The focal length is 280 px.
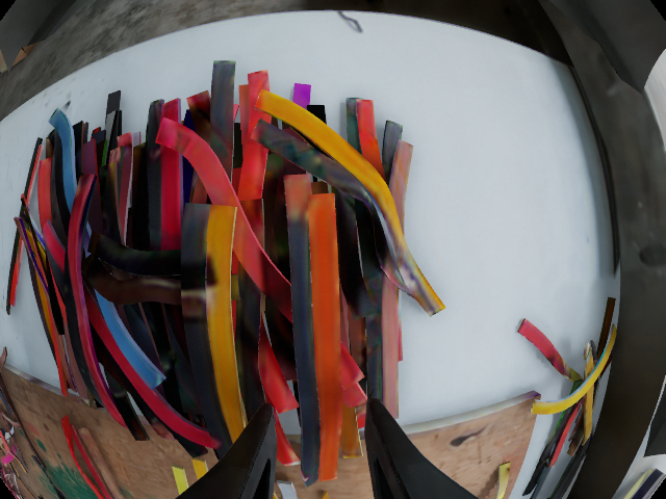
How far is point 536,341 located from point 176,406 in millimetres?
196

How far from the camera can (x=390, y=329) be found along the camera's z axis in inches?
4.88

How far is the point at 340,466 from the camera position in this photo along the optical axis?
0.12 metres

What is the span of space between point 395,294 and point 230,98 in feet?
0.36

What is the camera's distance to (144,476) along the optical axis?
0.12m

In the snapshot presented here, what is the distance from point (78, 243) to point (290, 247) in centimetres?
8.3

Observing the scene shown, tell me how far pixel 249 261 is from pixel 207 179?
1.33 inches

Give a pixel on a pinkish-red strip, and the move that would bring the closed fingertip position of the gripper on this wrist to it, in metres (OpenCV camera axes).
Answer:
[531, 332], offset (0.123, -0.008, 0.045)

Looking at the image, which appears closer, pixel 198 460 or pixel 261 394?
pixel 261 394

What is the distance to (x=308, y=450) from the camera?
0.10 meters

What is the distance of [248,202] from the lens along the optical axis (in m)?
0.10

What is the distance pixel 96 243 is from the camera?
83 millimetres

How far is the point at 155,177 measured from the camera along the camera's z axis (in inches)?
3.48

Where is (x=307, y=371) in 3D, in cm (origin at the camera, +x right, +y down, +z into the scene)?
(-0.9, 4.4, 9.3)

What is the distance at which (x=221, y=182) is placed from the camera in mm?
91

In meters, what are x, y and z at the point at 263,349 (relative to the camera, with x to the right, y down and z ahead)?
(-0.027, 0.039, 0.101)

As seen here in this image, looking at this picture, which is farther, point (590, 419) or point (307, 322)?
point (590, 419)
